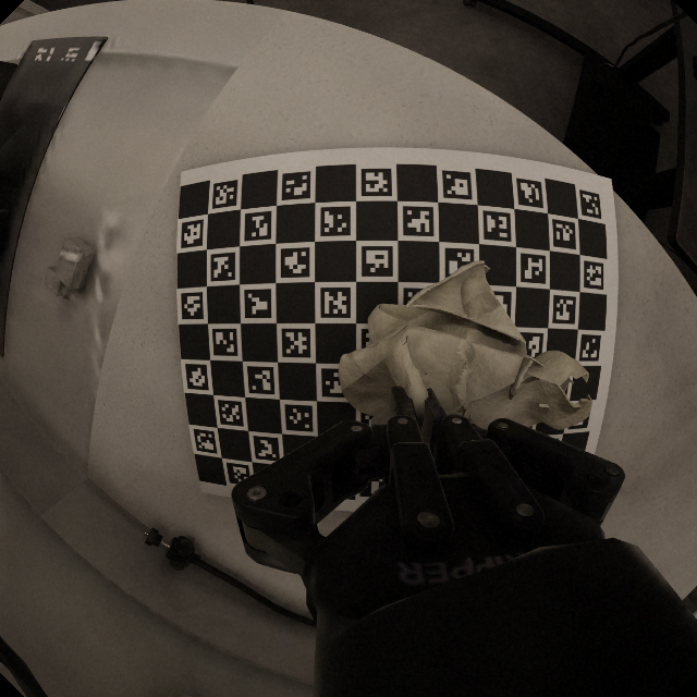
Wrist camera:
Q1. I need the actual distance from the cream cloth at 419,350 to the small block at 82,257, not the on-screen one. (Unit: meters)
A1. About 0.330 m

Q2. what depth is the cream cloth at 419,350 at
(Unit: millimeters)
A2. About 166 mm

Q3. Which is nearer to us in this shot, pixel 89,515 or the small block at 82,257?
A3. The small block at 82,257

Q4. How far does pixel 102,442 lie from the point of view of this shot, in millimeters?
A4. About 317 mm

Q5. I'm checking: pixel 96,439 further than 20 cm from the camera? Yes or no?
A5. Yes

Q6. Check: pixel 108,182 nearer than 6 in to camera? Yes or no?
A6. No

